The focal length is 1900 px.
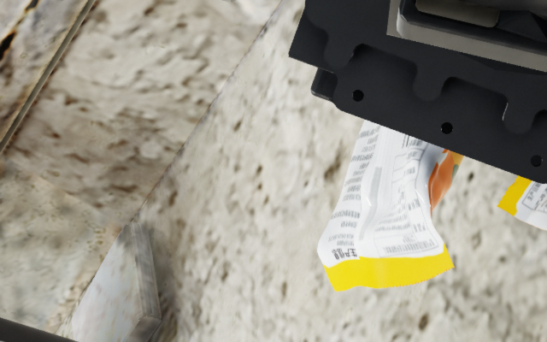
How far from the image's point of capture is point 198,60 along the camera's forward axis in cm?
89.9

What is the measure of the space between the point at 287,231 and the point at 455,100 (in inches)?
15.97

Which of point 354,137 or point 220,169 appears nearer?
point 354,137

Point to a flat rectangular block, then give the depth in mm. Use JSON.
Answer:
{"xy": [133, 297], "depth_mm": 894}

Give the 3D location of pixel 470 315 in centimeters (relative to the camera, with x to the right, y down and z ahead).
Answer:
(6.8, 5.0, 66.0)

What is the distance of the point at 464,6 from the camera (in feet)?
0.808

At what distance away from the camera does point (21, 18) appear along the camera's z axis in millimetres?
858

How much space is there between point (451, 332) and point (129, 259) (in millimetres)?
280

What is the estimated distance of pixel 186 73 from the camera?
90.3 centimetres

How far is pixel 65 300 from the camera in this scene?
98.7 centimetres

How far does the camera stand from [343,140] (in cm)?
78.6

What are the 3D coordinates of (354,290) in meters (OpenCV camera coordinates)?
(0.031, 0.046, 0.737)

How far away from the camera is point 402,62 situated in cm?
40.2

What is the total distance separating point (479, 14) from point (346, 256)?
28.9 cm

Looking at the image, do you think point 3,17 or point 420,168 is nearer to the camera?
point 420,168

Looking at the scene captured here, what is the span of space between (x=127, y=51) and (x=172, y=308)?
122 millimetres

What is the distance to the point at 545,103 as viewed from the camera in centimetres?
39.4

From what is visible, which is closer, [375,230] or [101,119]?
[375,230]
